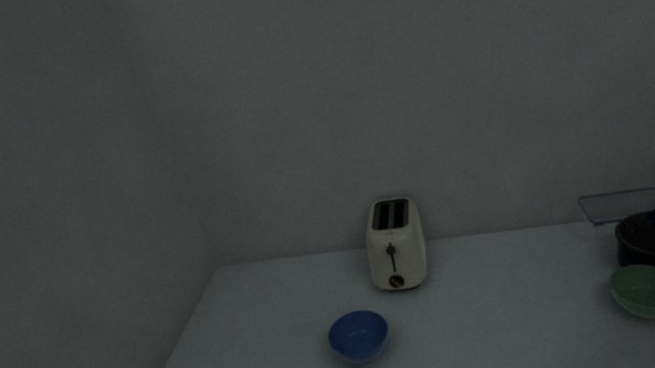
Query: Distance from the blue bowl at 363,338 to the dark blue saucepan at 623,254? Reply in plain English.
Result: The straight-line distance between the dark blue saucepan at 623,254 and the blue bowl at 363,338 is 23.1 in.
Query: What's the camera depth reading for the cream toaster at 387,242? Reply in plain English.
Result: In camera coordinates, the cream toaster at 387,242 has a depth of 43.9 in.
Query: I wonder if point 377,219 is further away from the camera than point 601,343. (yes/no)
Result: Yes
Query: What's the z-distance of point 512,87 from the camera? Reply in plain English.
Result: The camera sees point 512,87 at a depth of 43.6 in.
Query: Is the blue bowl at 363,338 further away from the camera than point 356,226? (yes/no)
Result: No
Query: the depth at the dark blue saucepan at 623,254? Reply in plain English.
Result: In this image, the depth of the dark blue saucepan at 623,254 is roughly 40.7 in.
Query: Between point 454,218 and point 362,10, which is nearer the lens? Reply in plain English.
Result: Of point 362,10 and point 454,218, the camera is closer to point 362,10.
